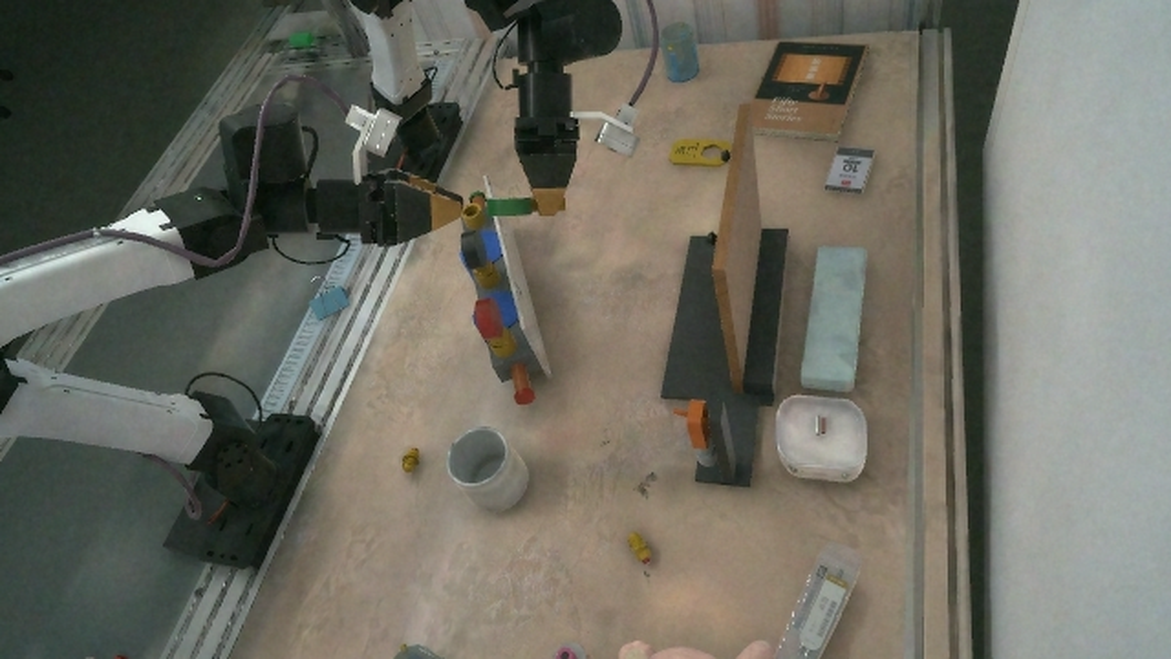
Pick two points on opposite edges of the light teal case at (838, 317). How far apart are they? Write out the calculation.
True size ≈ 5.7 cm
Endpoints: (808, 314), (859, 320)
Size in pixels = √((859 - 808)² + (320 - 314)²) = 51 px
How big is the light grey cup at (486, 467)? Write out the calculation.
True size ≈ 9.9 cm
Endpoints: (459, 435), (515, 502)
Size in pixels = √((515 - 459)² + (502 - 435)²) = 87 px
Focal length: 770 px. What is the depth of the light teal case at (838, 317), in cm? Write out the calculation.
Depth = focal length × true size / size in pixels = 770 × 5.7 / 51 = 86.1 cm
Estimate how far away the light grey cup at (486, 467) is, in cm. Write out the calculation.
Depth = focal length × true size / size in pixels = 770 × 9.9 / 87 = 87.6 cm
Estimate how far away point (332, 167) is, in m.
1.35
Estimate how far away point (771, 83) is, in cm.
117.4
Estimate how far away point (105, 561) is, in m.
0.98
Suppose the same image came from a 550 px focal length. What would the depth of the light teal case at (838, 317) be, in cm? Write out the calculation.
Depth = focal length × true size / size in pixels = 550 × 5.7 / 51 = 61.5 cm
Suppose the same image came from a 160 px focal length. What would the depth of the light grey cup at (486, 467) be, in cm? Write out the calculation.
Depth = focal length × true size / size in pixels = 160 × 9.9 / 87 = 18.2 cm
